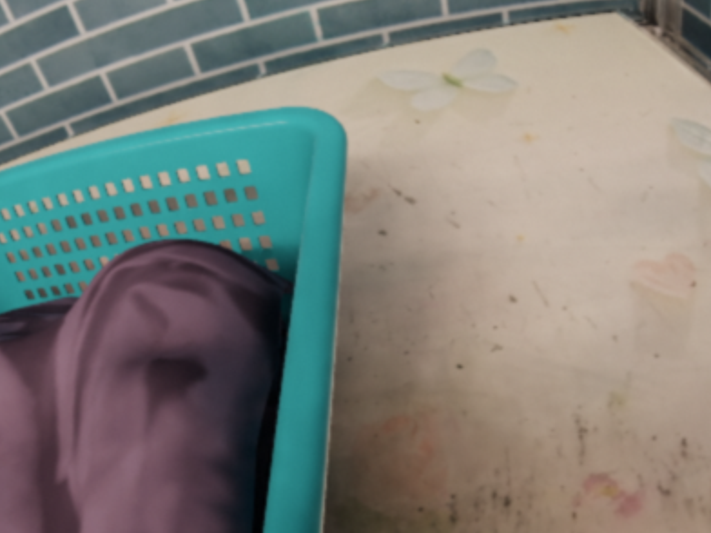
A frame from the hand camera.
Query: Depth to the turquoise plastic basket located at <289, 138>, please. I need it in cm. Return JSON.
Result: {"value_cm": 25.2}
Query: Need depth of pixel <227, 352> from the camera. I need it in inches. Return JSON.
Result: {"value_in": 6.8}
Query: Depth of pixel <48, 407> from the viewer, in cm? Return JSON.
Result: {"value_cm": 16.4}
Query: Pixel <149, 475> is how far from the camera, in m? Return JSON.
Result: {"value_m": 0.132}
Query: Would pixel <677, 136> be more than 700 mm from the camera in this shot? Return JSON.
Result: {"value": false}
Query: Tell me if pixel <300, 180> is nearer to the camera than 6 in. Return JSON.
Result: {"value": false}
